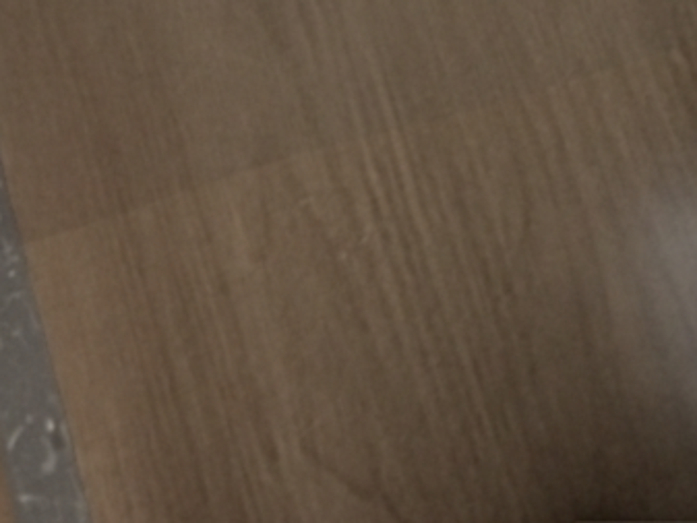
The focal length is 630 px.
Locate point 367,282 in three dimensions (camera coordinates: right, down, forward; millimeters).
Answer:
(9, 7, 211)

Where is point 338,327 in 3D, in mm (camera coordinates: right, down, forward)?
(0, 21, 211)

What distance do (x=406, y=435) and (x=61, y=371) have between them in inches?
4.26

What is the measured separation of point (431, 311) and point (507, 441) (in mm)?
46

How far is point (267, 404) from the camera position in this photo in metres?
0.214

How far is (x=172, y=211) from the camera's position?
24.3 cm

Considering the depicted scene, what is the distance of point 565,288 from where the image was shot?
0.184 metres

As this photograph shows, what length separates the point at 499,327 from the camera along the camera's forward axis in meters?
0.190

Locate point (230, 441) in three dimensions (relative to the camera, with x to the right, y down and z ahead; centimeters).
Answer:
(-3.0, 5.5, 21.6)

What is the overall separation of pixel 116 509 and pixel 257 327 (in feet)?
0.218

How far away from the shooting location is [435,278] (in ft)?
0.663

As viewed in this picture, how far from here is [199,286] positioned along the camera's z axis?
233 millimetres

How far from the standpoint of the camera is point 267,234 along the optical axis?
228mm

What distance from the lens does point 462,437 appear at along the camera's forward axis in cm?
18.7

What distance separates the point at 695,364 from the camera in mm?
162
